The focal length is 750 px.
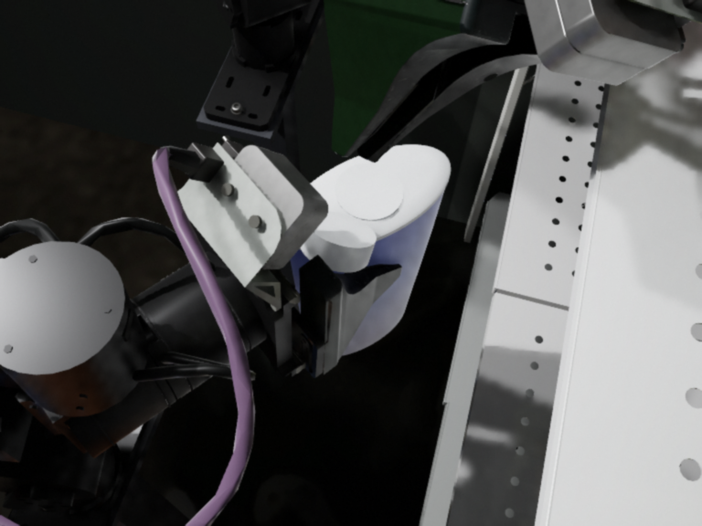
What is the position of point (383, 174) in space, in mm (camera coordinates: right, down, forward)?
(18, -50, 424)

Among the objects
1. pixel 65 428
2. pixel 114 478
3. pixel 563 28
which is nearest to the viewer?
pixel 563 28

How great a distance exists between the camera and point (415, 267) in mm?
499

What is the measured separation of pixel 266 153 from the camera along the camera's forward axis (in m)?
0.320

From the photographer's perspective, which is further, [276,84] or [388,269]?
[276,84]

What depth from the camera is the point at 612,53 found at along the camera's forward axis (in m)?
0.223

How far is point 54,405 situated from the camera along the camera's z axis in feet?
1.026

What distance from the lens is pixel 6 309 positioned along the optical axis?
0.942 feet

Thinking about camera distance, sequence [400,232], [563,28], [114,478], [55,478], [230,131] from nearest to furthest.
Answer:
[563,28], [400,232], [55,478], [114,478], [230,131]

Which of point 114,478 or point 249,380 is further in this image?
point 114,478

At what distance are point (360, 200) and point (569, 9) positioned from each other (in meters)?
0.211

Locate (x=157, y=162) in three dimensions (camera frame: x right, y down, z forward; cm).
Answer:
(-7.4, -3.9, 28.7)

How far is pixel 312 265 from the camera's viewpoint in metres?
0.359

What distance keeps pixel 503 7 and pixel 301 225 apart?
0.118 meters

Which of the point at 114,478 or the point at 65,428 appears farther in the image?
the point at 114,478

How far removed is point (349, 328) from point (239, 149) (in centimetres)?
13.7

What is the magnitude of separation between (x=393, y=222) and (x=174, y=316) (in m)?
0.129

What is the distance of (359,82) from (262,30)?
0.435 m

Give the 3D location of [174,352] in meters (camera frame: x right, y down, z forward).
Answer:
(-0.085, 0.043, 0.358)

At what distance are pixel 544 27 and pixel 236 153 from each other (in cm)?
15.3

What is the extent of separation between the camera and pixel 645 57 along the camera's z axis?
22.9cm

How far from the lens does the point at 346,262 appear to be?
38.3 centimetres

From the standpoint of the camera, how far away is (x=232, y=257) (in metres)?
0.319
